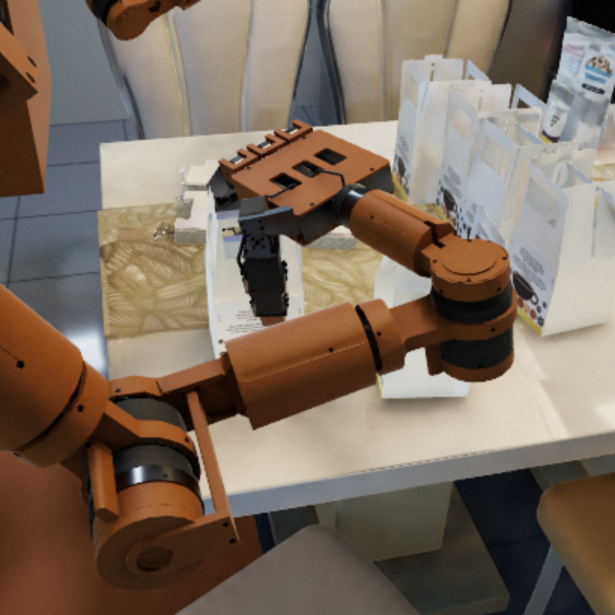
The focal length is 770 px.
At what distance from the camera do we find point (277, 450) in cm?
82.1

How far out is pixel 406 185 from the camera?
4.127ft

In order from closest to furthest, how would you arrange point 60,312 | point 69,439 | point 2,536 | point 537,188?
point 69,439
point 537,188
point 2,536
point 60,312

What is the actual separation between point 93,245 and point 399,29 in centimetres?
125.6

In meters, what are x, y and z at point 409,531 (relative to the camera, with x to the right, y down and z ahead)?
(0.192, 0.420, 1.459)

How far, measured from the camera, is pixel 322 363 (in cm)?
59.4

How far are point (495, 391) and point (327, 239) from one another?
0.360 m

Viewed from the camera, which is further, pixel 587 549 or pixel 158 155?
pixel 158 155

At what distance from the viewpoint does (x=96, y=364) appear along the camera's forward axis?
2.016 meters

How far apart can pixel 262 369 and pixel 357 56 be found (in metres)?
1.305

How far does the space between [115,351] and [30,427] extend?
0.492m

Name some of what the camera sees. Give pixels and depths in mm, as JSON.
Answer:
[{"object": "white gift box", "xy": [572, 254], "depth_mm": 928}]

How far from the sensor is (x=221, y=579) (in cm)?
113.9

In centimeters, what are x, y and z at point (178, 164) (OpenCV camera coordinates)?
(-23.1, -25.5, 137.5)

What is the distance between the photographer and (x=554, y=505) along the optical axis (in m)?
1.103

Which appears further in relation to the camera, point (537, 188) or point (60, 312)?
point (60, 312)

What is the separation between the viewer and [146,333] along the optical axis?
975 millimetres

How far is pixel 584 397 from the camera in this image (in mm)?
900
